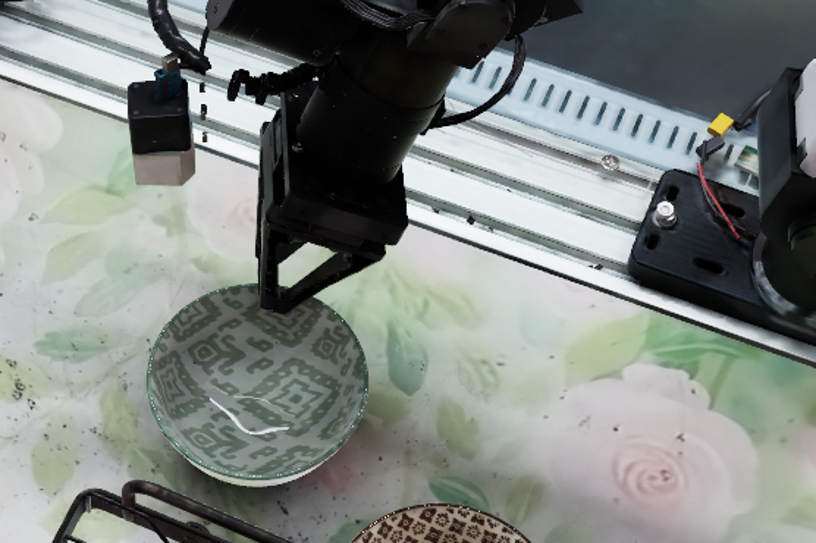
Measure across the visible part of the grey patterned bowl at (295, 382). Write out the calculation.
Real size ~ 11.6 cm
Edge pixels: (183, 307), (331, 455)
Size in the image = sqrt((331 - 183)**2 + (455 - 307)**2) = 209 px
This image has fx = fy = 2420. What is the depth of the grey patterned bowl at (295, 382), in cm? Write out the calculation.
Depth = focal length * real size / size in the image = 2420 * 11.6 / 209 = 134.3 cm
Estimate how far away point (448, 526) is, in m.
1.252
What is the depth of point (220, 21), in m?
1.156
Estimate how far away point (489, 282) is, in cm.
137.6
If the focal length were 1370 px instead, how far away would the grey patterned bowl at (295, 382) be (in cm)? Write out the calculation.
Depth = focal length * real size / size in the image = 1370 * 11.6 / 209 = 76.0 cm
